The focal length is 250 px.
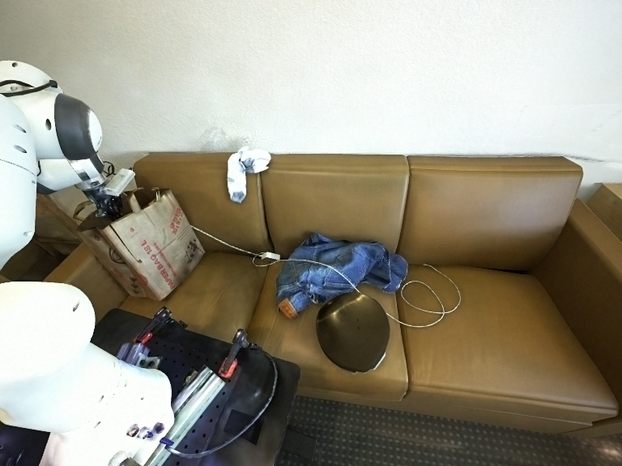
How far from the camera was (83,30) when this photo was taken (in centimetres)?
87.2

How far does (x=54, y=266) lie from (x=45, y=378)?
2.315 metres

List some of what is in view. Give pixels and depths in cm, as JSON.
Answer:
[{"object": "blue denim jeans", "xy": [352, 258], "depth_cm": 99.9}, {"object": "brown paper bag", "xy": [179, 251], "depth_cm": 109.0}, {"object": "dark glossy oval shell", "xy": [349, 336], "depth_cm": 84.2}]

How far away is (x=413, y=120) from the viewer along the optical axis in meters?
0.932

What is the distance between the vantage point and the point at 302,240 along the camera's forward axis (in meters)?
1.129

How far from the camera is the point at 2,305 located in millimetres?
236

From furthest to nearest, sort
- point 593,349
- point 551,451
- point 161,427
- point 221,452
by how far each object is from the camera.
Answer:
1. point 551,451
2. point 593,349
3. point 221,452
4. point 161,427

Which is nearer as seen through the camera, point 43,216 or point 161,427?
point 161,427

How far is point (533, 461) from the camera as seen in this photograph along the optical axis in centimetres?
98.8

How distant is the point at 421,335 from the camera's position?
35.41 inches

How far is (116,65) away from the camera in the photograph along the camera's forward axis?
939 millimetres

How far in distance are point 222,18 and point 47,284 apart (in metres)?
0.895

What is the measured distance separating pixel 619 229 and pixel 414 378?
935 millimetres

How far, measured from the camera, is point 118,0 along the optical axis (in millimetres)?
799

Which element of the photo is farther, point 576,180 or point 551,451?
point 551,451

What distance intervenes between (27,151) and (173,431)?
1.691ft

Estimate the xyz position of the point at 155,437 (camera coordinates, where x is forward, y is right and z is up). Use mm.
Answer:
(461, -284, -372)

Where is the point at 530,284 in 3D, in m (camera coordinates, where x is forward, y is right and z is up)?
(1.037, 0.896, -0.210)
